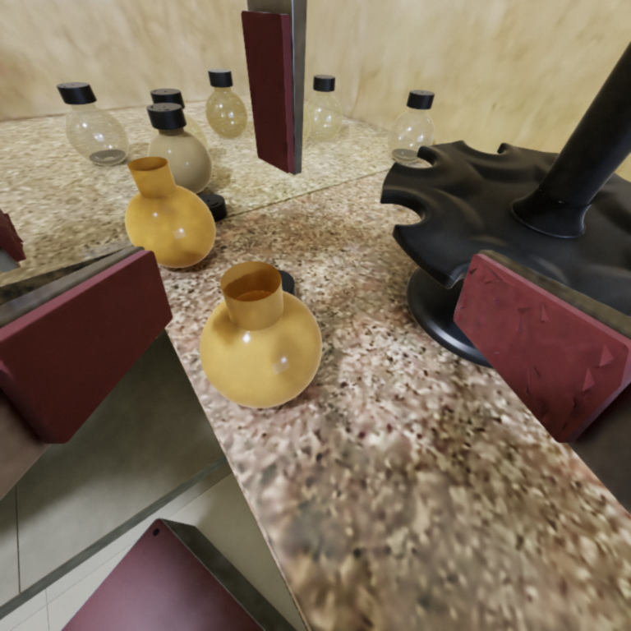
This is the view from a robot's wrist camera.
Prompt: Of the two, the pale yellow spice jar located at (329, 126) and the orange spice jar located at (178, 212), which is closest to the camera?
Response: The orange spice jar.

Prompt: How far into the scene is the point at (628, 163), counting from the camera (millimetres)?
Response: Around 373 mm.

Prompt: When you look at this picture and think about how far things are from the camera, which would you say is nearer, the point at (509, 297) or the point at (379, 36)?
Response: The point at (509, 297).

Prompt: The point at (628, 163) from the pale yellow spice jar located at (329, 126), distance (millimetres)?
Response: Around 462 mm.

